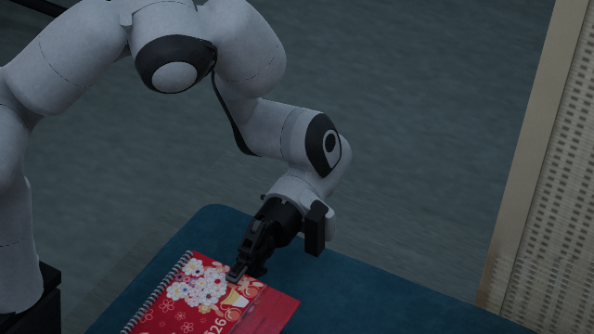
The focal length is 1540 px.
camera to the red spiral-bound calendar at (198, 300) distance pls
The red spiral-bound calendar at (198, 300) sits about 2.46 m away.
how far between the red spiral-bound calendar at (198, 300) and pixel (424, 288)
It's about 0.46 m.
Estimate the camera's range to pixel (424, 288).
Approximately 2.71 m.
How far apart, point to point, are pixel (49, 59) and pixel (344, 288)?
Somewhere around 0.73 m.
